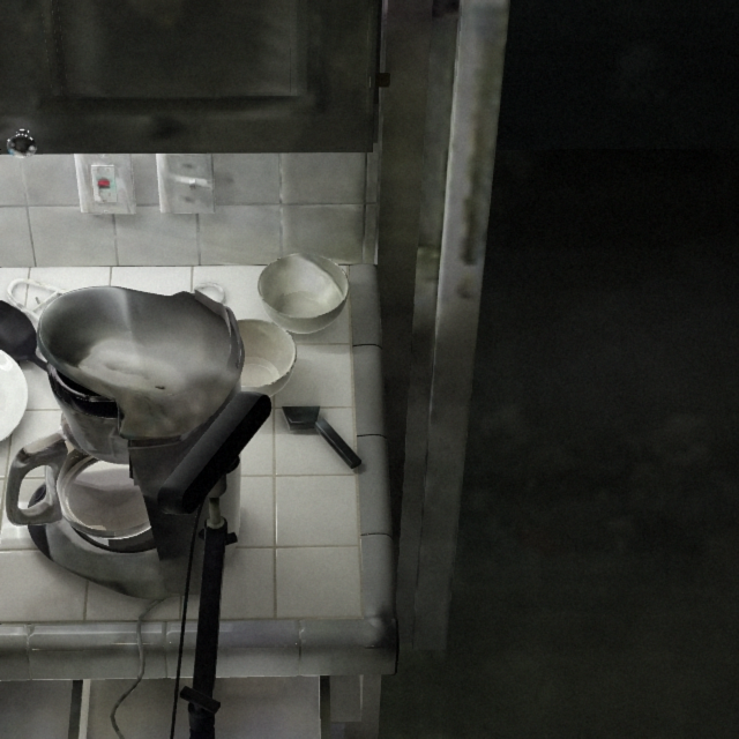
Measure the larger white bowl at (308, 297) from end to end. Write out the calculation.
True size ≈ 11.9 cm
Opposite edges: (258, 293), (348, 293)
Size in pixels = 348 − 258 = 90 px
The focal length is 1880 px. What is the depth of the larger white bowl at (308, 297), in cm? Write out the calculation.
Depth = focal length × true size / size in pixels = 1880 × 11.9 / 90 = 248.6 cm
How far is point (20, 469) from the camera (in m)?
2.105
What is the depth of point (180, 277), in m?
2.569
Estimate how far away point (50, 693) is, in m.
2.323
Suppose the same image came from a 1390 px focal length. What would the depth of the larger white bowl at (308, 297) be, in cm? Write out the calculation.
Depth = focal length × true size / size in pixels = 1390 × 11.9 / 90 = 183.8 cm
